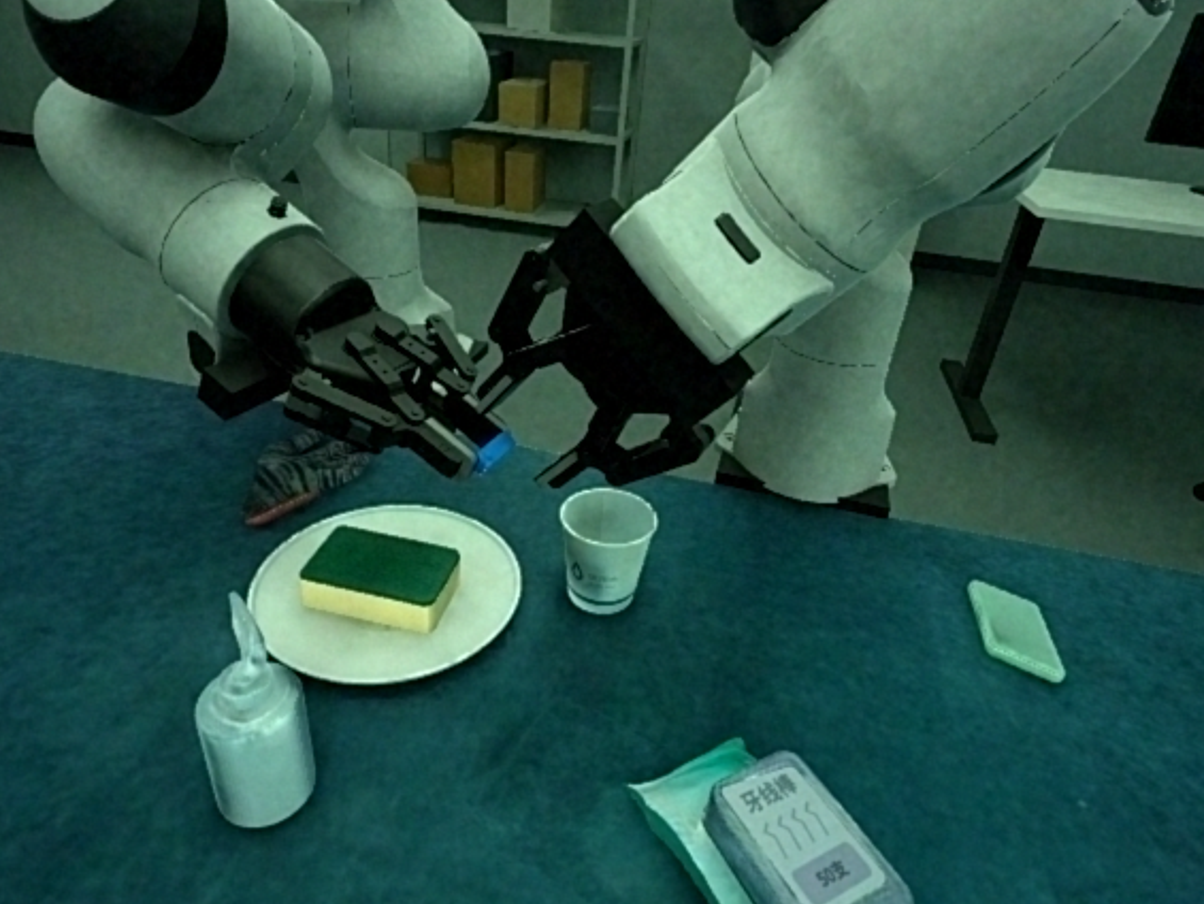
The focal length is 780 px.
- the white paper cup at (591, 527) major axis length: 10 centimetres
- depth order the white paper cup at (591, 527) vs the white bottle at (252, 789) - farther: the white paper cup
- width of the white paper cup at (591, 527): 6 centimetres
